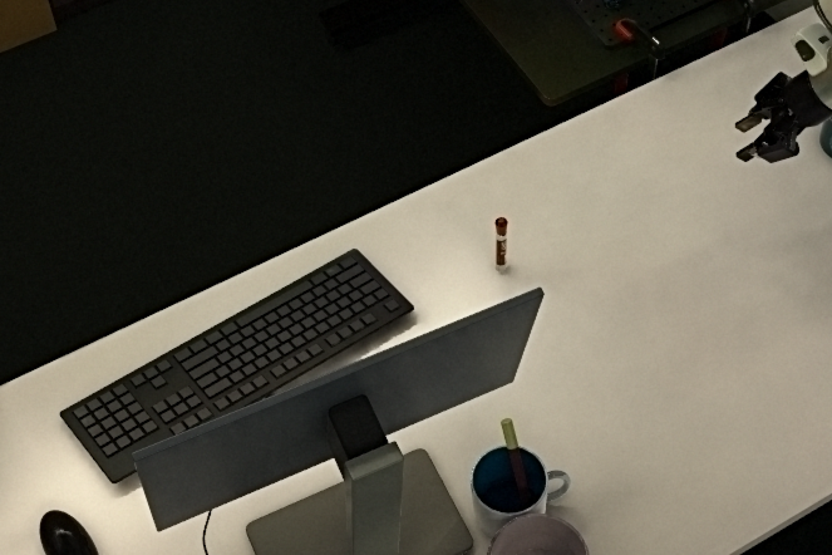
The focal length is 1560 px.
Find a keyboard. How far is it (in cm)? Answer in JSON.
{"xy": [231, 347], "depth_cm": 227.9}
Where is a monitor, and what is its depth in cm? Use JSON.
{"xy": [421, 505], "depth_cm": 213.7}
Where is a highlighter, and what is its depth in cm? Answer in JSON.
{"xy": [520, 476], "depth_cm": 209.6}
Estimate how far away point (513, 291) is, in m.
2.365
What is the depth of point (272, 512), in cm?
213.0
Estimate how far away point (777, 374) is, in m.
2.278
